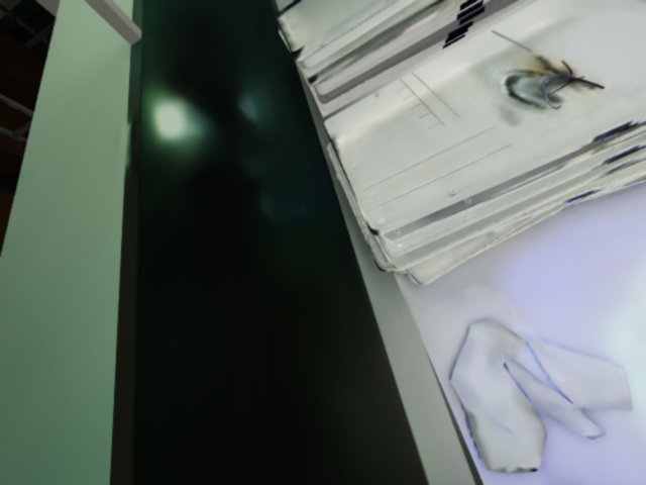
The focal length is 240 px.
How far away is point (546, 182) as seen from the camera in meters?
0.18

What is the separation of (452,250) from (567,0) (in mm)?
262

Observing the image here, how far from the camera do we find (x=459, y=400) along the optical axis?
24.9 centimetres

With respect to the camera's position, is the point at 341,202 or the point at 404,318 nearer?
the point at 404,318

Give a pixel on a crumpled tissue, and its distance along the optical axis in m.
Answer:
(486, 396), 0.234 m

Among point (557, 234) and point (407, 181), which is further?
point (557, 234)

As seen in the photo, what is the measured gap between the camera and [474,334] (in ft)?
0.83

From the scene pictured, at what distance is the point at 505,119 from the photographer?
202 millimetres

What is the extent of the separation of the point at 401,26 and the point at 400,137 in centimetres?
11.7

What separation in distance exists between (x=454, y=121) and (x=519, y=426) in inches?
11.24

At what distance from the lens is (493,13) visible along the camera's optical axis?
279 millimetres

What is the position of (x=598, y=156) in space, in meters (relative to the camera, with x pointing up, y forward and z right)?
(0.064, 0.179, 0.203)

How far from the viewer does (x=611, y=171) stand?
178 mm

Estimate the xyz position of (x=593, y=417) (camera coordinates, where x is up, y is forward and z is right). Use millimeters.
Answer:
(-156, 216, 240)

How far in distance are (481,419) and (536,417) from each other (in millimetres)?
45

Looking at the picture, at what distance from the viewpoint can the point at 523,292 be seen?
10.07 inches

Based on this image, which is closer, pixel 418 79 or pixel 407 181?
pixel 407 181

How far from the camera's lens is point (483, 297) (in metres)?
0.27
